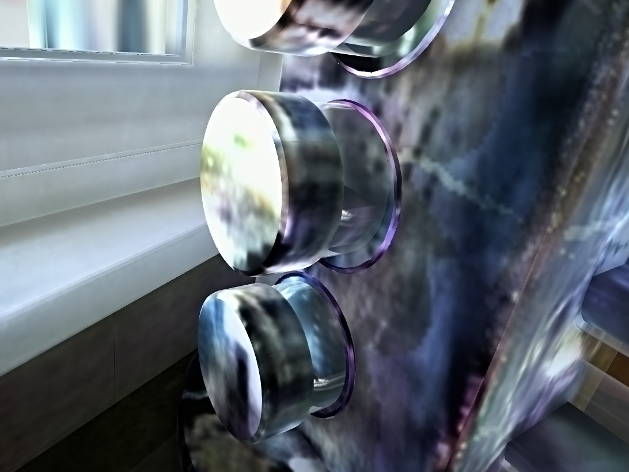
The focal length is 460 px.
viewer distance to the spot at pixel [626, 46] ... 7.7 centimeters.
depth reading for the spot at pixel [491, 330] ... 10.2 centimeters.
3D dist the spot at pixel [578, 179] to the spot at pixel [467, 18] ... 4.0 centimeters.
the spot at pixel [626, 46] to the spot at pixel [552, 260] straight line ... 4.0 centimeters.
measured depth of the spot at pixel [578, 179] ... 8.6 centimeters.
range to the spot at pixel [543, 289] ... 9.9 centimeters.
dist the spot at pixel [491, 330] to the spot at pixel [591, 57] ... 5.7 centimeters.
